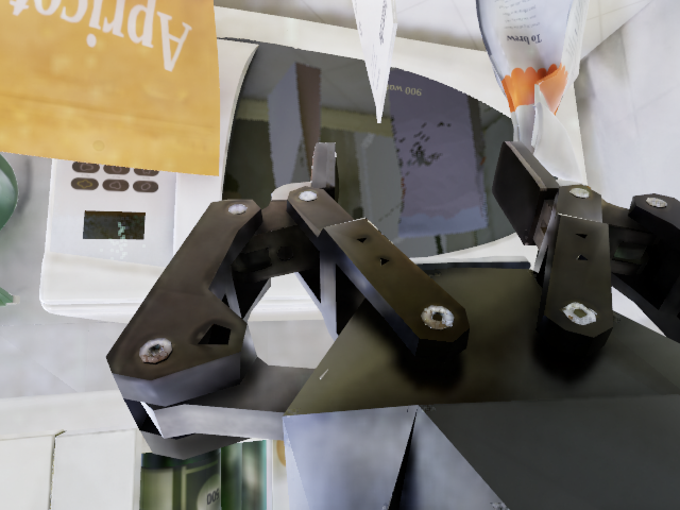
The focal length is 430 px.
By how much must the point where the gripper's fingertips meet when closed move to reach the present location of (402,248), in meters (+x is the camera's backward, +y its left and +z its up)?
(-0.184, -0.022, -0.030)

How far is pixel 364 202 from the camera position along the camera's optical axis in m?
0.351

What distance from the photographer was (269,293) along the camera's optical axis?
31.8cm

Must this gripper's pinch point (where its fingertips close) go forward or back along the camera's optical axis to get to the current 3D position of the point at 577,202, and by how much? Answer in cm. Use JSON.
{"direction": "back", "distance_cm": 5.1}

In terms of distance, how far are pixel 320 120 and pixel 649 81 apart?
298 millimetres

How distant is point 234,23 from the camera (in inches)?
13.77

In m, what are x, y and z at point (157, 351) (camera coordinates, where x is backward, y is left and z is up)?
(-0.076, 0.031, -0.017)

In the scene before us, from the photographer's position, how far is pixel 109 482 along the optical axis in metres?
0.285

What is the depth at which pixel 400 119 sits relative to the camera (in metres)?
0.372

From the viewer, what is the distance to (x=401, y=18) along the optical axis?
394 millimetres

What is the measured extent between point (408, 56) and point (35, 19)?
27.2 centimetres

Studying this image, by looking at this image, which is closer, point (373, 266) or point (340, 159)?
point (373, 266)

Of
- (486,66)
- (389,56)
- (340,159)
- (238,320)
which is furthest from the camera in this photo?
(486,66)

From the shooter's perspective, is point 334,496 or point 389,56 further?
point 389,56

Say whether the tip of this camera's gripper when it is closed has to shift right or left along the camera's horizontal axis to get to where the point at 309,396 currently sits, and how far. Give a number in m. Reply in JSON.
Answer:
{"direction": "left", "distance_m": 0.034}

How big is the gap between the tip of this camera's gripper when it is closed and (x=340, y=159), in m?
0.192

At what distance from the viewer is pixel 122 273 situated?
0.296 m

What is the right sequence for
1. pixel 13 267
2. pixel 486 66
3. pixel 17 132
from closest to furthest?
pixel 17 132 < pixel 486 66 < pixel 13 267

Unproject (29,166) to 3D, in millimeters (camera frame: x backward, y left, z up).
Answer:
(-612, 424, 121)

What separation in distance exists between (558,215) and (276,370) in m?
0.075

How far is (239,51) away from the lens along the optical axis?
33.5 cm

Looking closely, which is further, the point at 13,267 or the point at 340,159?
the point at 13,267

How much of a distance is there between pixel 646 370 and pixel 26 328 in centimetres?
68.3

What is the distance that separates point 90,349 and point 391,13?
58.2 centimetres

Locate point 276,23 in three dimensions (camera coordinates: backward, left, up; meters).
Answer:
(-0.359, 0.051, 0.190)

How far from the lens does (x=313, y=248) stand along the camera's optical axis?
0.403 ft

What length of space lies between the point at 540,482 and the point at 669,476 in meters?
0.013
